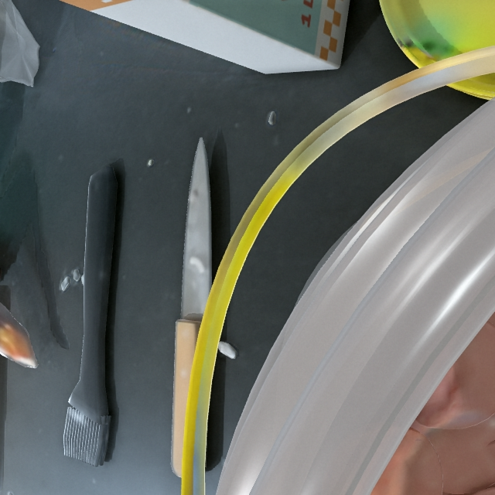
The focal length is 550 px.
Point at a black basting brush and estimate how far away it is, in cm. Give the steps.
Location: (93, 431)
Opposite edges: (83, 461), (113, 168)
Span in pixels = √((113 − 83)² + (461 − 168)²) = 295 px
Actual span ≈ 26.6 cm
Distance = focal length × actual span / span in pixels = 550 × 26.6 / 295 = 49.6 cm
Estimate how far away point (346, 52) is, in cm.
33.7
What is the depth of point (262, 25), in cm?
28.7
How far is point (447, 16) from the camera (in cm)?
29.0
